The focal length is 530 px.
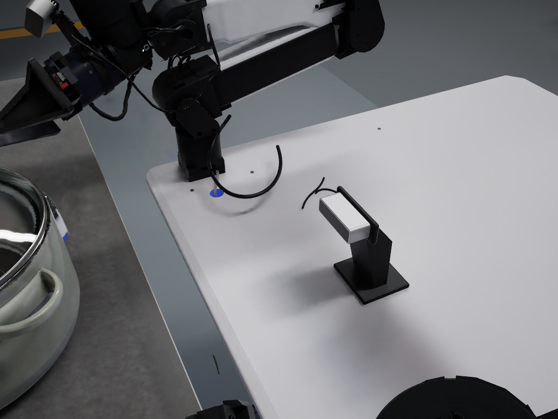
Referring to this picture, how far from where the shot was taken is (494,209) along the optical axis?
0.698 metres

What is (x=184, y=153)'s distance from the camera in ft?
2.408

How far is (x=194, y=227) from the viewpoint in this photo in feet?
2.216

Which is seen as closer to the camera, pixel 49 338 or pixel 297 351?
pixel 49 338

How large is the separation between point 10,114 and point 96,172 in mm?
253

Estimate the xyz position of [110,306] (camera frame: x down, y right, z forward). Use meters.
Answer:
(0.105, -0.183, 0.574)

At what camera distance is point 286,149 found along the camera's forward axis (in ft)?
2.675

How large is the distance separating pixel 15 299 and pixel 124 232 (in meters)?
0.254

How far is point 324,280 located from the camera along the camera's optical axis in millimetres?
603

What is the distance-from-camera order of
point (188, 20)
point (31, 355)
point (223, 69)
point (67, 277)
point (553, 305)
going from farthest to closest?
point (223, 69) > point (188, 20) > point (553, 305) > point (67, 277) > point (31, 355)

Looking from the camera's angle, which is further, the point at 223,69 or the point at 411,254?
the point at 223,69

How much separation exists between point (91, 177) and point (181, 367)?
1.203ft

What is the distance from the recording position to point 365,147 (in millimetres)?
819

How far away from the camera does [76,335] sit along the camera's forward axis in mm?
542

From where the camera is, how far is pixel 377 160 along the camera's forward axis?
0.791m

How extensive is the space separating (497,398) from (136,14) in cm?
55.8

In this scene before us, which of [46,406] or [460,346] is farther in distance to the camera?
[460,346]

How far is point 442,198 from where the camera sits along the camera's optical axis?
0.718 m

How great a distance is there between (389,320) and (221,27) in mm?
396

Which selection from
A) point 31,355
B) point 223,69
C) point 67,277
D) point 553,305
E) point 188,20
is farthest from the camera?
point 223,69

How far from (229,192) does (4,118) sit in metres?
0.267

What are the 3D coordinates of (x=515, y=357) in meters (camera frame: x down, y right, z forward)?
(0.144, 0.231, 0.520)

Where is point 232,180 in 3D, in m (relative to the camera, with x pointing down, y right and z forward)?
(-0.041, -0.066, 0.754)
